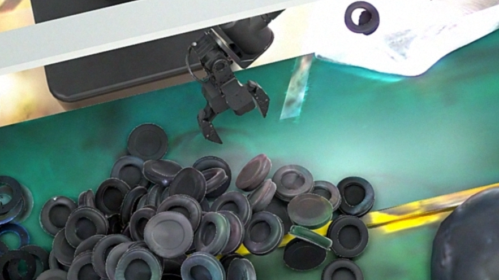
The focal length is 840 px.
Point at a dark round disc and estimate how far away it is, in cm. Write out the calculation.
Location: (154, 136)
Edge pixels: (130, 133), (166, 150)
Span in the image = sqrt((166 - 130)^2 + (150 - 133)^2) = 40 px
Real span: about 9.5 cm
Depth = focal length * real span / span in the image = 840 * 9.5 / 40 = 199.5 cm
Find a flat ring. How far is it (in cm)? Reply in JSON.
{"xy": [24, 216], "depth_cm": 192.1}
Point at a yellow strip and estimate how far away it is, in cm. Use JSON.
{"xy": [415, 210], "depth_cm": 185.8}
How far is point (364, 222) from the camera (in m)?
1.857
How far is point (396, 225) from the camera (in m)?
1.874
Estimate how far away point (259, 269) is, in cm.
186.4
